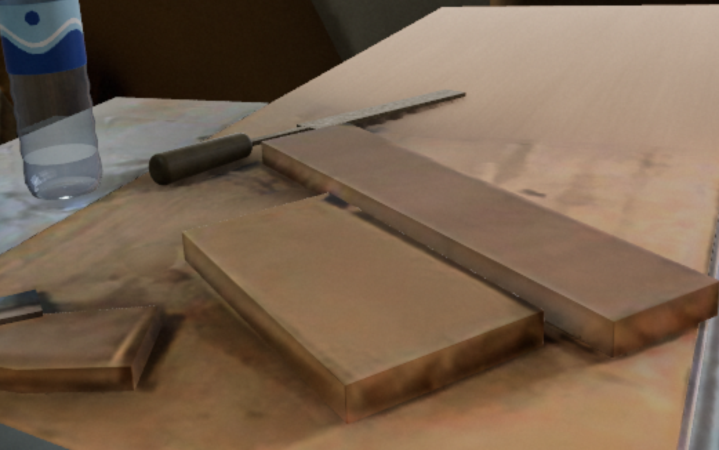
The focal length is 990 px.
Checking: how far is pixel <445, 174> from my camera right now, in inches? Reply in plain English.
27.0 in from the camera.

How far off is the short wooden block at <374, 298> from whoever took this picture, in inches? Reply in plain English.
19.8 in or so.

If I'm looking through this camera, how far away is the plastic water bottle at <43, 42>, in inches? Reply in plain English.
Estimated at 26.9 in.

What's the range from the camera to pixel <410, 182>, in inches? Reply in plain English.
Maybe 26.5 in.

